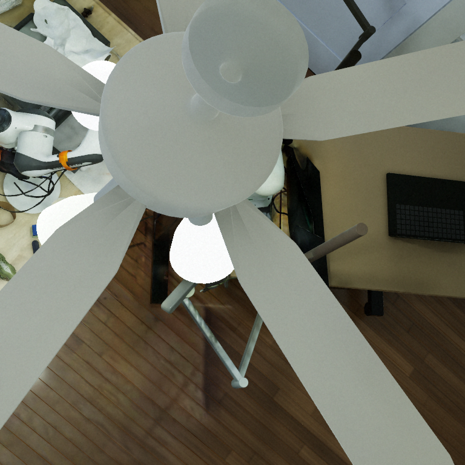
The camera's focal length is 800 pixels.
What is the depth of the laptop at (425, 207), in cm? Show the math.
Real size ~ 24.4 cm
Edge pixels: (422, 239), (428, 177)
Size in pixels = sqrt((428 - 422)**2 + (239 - 177)**2) = 62 px
Depth = focal length * real size / size in pixels = 800 * 24.4 / 62 = 314.8 cm
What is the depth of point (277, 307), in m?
1.144
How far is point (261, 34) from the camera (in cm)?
94.0
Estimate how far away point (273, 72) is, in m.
0.936
